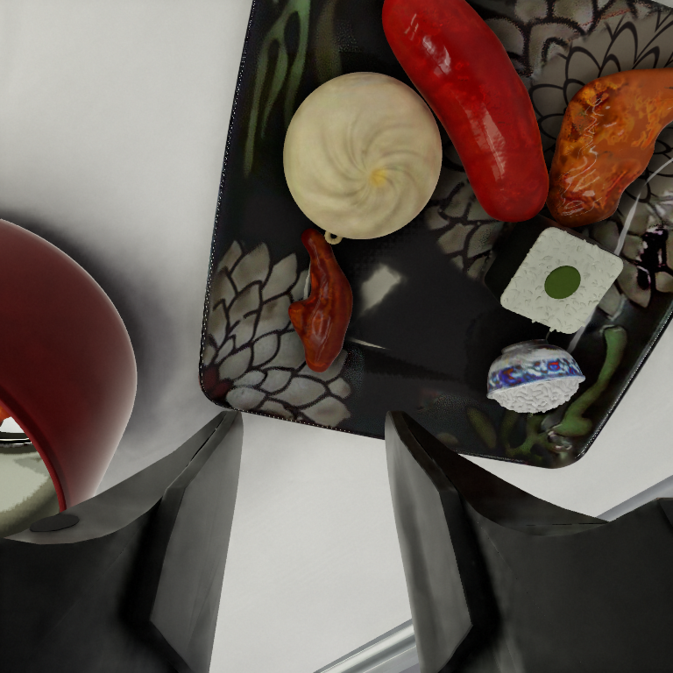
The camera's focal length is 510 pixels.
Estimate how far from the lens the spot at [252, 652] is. Roughly 37.4 centimetres
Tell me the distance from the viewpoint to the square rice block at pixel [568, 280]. Roughly 20.8 centimetres
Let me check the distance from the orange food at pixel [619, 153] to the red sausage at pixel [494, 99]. Roughly 5.9 centimetres
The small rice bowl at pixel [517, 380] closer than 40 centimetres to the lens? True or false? True
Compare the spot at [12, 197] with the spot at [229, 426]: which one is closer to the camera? The spot at [229, 426]
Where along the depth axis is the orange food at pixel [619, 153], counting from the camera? Roughly 19.4 centimetres
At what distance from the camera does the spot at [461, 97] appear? Roughly 17.3 centimetres
